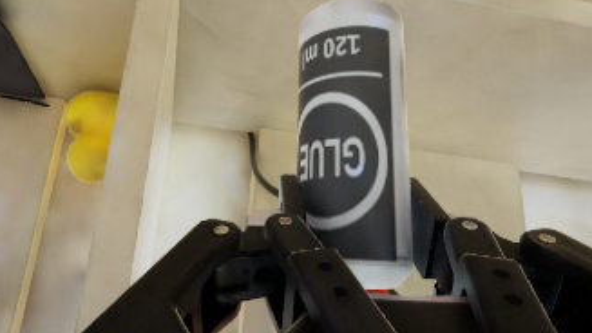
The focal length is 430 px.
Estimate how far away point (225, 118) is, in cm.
42.7
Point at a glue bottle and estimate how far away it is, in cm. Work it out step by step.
Pixel: (377, 203)
Endpoints: (297, 146), (407, 141)
Size in pixels = sqrt((407 - 297)**2 + (146 - 141)**2) = 110 px
Actual size ~ 3.9 cm
Distance from the camera = focal length * actual size / size in pixels = 430 * 3.9 / 110 = 15.2 cm
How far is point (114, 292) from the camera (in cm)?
16.5
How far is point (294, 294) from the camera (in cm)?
10.0
